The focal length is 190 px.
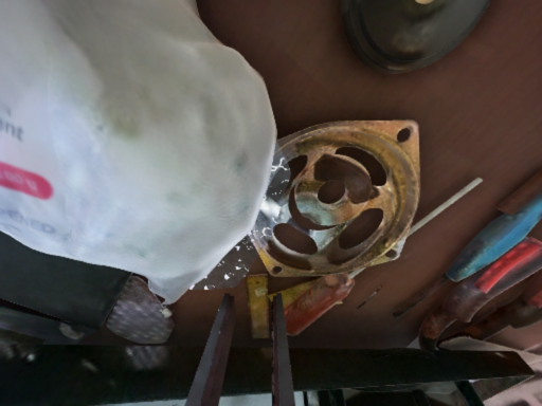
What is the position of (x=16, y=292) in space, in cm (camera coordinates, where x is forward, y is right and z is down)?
(12.9, -17.2, 6.1)

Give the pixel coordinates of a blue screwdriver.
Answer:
[516, 214]

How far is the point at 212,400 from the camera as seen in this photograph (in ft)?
0.25

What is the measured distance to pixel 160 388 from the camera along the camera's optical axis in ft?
0.40

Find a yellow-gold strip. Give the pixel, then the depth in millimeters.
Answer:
[260,306], 141 millimeters

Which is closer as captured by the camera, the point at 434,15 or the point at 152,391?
the point at 434,15

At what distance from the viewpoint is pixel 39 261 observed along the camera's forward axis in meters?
0.12

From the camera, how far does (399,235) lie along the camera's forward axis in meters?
0.10

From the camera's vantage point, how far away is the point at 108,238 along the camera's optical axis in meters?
0.06

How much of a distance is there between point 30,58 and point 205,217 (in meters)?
0.05

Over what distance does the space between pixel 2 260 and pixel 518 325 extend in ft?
1.11

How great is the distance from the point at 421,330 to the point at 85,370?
9.72 inches

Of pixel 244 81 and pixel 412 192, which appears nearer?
pixel 244 81

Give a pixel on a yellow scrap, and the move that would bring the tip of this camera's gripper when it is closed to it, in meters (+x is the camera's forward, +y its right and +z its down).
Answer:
[293, 293], offset (0.007, 0.028, -0.005)

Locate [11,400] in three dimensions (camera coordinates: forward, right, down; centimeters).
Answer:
(11.8, -16.2, 12.3)

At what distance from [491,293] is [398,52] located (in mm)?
147

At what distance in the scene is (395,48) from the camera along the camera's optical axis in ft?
0.21

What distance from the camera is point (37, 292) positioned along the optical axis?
129 mm

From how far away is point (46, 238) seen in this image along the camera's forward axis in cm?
6.3

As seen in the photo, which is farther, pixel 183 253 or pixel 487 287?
pixel 487 287
